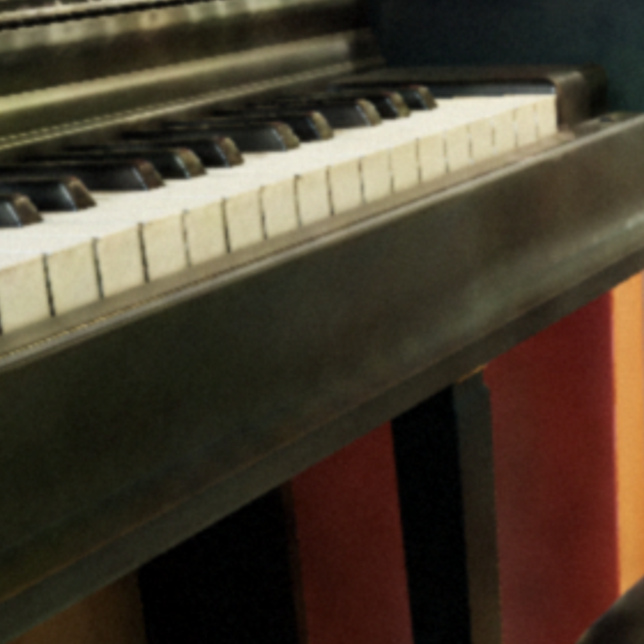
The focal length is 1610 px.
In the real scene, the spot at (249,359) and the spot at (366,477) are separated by 0.74 m, point to point.
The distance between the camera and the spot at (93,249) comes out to 0.54 m.
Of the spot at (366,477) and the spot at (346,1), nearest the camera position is the spot at (346,1).
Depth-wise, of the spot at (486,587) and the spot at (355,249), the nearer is the spot at (355,249).
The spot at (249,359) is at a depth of 0.56 m.
